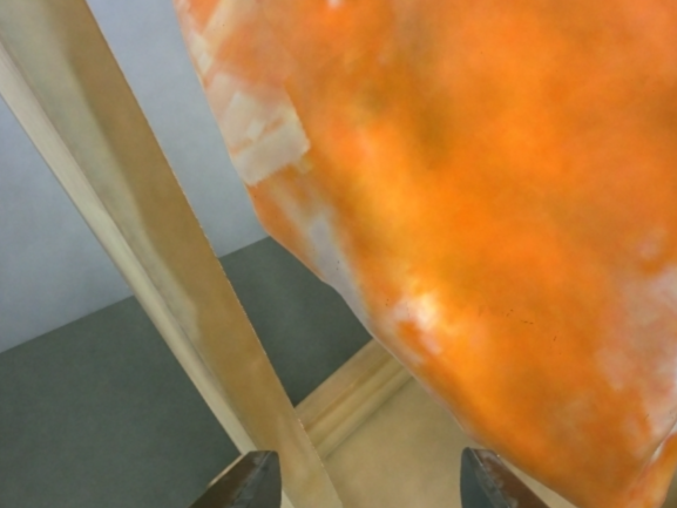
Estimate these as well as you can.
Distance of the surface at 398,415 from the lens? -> 20.8 inches
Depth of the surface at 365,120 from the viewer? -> 9.9 inches
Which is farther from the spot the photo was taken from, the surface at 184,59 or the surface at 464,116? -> the surface at 184,59
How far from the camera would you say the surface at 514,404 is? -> 9.6 inches
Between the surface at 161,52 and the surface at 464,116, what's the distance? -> 14.3 inches
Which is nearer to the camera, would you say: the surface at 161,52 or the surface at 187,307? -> the surface at 187,307
